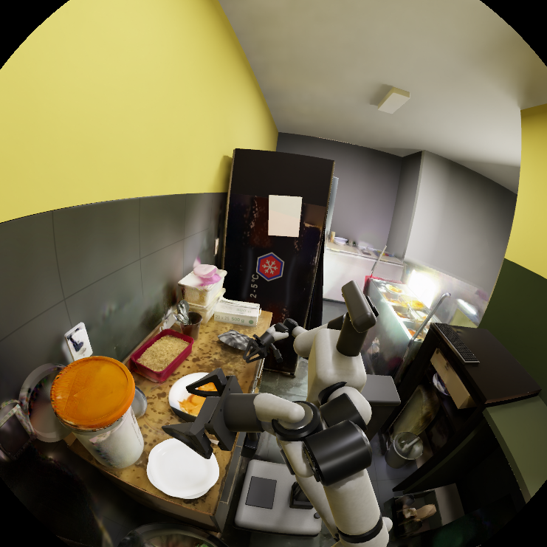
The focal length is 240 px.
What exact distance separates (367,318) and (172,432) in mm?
364

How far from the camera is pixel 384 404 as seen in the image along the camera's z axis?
0.497 metres

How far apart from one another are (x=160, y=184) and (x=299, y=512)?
181.3 centimetres

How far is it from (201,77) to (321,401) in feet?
4.867

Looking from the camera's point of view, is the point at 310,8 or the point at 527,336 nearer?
the point at 310,8

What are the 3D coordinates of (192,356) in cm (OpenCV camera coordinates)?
(-38.2, 38.9, 101.7)

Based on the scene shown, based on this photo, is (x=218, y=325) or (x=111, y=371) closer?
(x=111, y=371)

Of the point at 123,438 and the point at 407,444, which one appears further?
the point at 407,444

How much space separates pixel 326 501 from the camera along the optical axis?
0.265m

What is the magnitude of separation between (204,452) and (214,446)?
50.7cm

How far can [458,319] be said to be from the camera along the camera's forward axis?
1.667m

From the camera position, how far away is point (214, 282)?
1.285 m

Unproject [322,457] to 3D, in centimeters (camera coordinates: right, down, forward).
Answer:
(4.7, 17.5, 17.3)

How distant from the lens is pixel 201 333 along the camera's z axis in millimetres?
1198

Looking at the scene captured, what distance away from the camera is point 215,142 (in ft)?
4.503

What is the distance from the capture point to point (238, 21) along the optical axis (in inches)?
34.90

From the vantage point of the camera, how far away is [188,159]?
1095 mm
